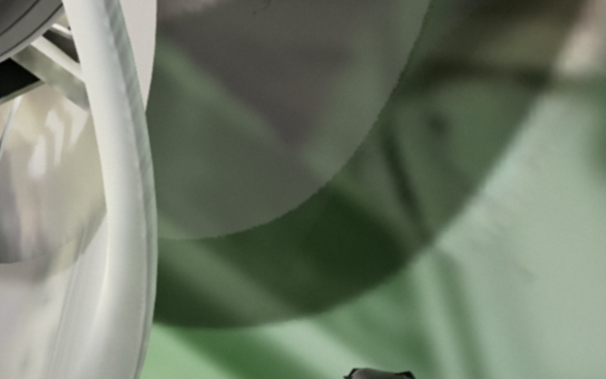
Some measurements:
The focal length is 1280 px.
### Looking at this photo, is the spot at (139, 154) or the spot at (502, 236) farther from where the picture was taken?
the spot at (502, 236)

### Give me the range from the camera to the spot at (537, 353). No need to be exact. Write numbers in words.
sixteen centimetres

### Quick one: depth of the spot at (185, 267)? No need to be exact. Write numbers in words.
eighteen centimetres

